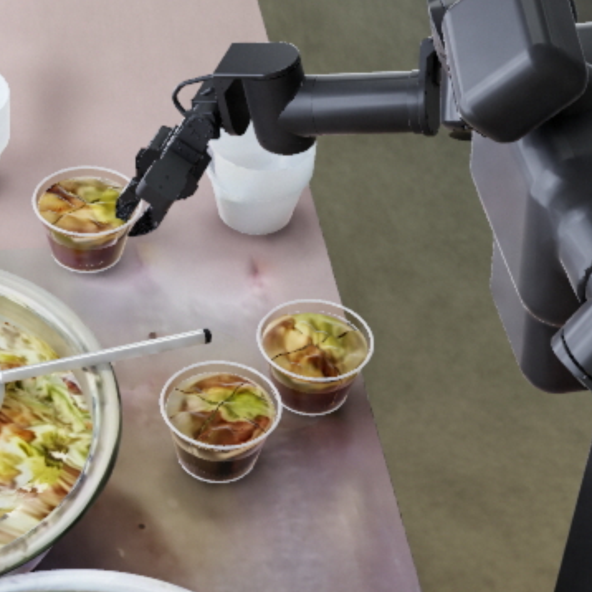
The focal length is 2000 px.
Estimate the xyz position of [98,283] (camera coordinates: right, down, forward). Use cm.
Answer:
(-26.4, -1.6, 267.3)

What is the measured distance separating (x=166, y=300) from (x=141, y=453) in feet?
0.919

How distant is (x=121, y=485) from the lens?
241.2 centimetres

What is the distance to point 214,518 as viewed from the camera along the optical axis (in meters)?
2.386

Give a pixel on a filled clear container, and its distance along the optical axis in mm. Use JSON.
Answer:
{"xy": [121, 242], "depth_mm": 2661}

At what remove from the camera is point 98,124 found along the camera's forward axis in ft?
9.610

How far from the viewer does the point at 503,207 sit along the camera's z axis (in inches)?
74.24

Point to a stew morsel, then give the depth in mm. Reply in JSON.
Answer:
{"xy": [192, 420], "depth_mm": 2385}

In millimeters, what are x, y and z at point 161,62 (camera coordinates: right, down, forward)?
(-207, -359, 3059)

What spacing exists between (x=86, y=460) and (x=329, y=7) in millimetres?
2454

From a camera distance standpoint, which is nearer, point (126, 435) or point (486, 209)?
point (486, 209)

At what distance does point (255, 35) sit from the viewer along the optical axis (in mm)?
3133

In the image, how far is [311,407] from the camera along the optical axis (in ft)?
8.230

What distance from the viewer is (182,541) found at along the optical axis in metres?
2.355

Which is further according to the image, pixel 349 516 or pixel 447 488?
pixel 447 488

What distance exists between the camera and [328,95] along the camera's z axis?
240.5 centimetres

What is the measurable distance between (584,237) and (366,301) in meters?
2.045

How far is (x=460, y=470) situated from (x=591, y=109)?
1736 mm

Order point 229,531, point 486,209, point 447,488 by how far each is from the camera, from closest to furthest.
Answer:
point 486,209 < point 229,531 < point 447,488
